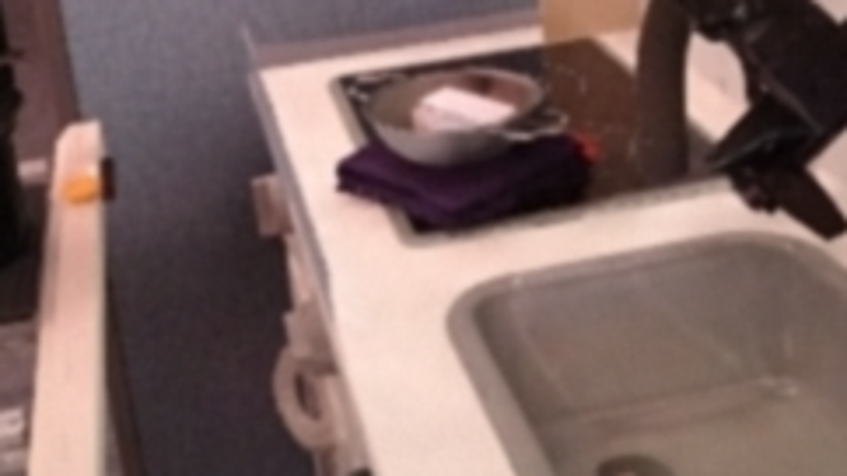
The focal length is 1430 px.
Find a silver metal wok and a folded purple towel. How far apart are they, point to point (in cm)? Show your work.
Silver metal wok: pixel (386, 113), depth ≈ 79.8 cm
Folded purple towel: pixel (432, 197), depth ≈ 72.9 cm
Difference across the image ≈ 4.7 cm
Depth difference = 79.8 − 72.9 = 6.9 cm
Distance = √(difference across the image² + depth difference²) = √(4.7² + 6.9²) = 8.3 cm
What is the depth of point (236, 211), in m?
1.130
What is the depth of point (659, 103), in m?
0.591
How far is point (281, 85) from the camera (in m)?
0.983
